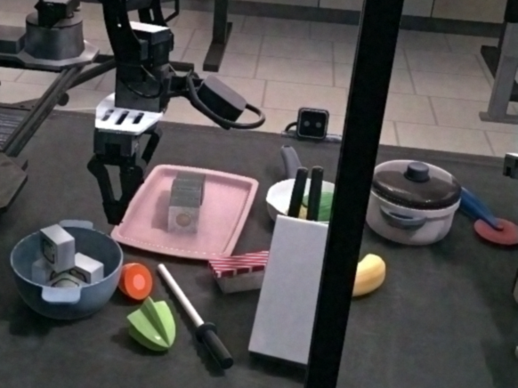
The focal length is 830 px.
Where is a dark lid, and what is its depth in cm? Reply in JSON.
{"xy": [395, 184], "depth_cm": 102.8}
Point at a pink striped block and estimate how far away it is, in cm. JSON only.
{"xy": [235, 279], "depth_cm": 92.2}
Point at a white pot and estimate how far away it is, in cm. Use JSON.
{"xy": [417, 232], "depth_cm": 101.8}
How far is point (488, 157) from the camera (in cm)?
127.3
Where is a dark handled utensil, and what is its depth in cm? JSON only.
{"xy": [221, 354], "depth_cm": 80.3}
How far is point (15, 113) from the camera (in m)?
1.341
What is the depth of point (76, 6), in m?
1.510
